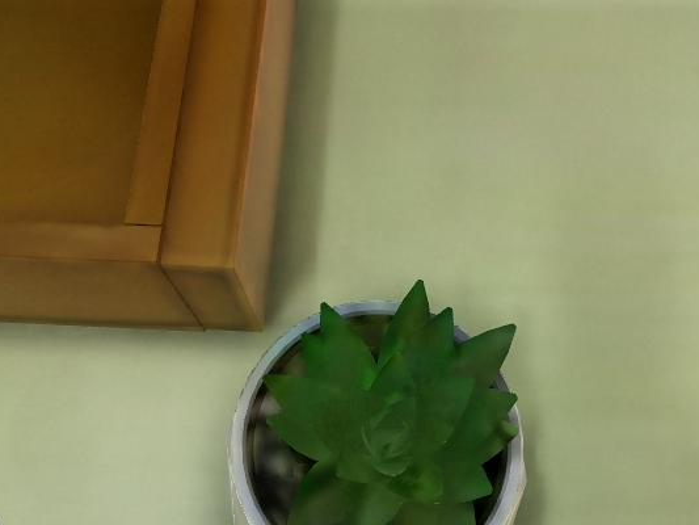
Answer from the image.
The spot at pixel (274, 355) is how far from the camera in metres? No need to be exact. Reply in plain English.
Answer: It's 0.15 metres away.
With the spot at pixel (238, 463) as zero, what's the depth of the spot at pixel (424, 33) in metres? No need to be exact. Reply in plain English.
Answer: My estimate is 0.09 metres.
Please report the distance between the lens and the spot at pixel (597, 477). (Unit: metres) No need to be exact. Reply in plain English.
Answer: Roughly 0.19 metres.
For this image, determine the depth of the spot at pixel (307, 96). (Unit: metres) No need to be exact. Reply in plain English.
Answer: Estimated at 0.23 metres.
